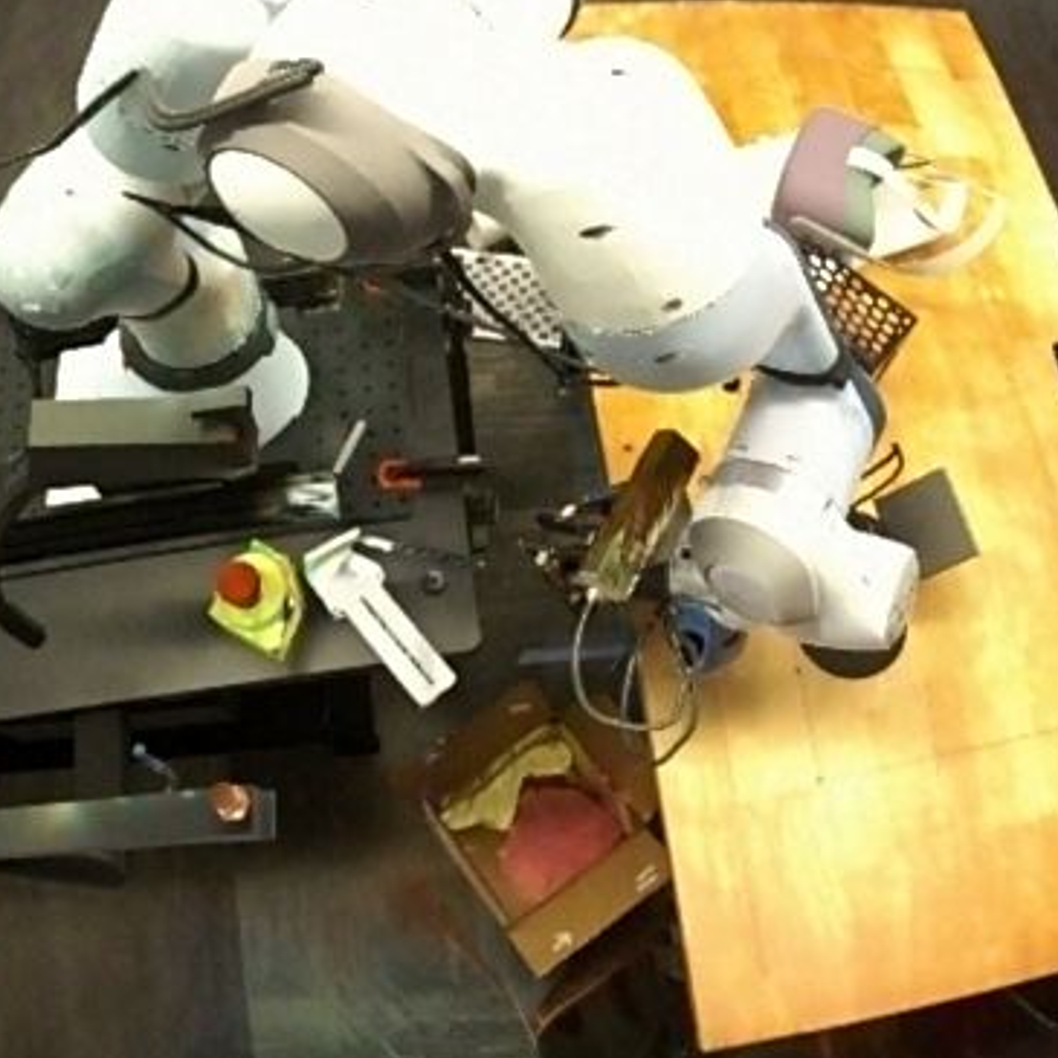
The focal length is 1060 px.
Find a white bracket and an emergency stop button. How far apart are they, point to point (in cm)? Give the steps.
White bracket: pixel (331, 569), depth ≈ 96.2 cm
Emergency stop button: pixel (247, 595), depth ≈ 85.7 cm
Gap across the image ≈ 5.5 cm
Depth gap = 96.2 − 85.7 = 10.5 cm
Straight-line distance = √(gap across the image² + depth gap²) = √(5.5² + 10.5²) = 11.9 cm
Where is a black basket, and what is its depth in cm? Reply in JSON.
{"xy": [871, 369], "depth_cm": 89.0}
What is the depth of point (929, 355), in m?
1.051
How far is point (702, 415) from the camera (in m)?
1.010
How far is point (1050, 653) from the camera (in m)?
0.977
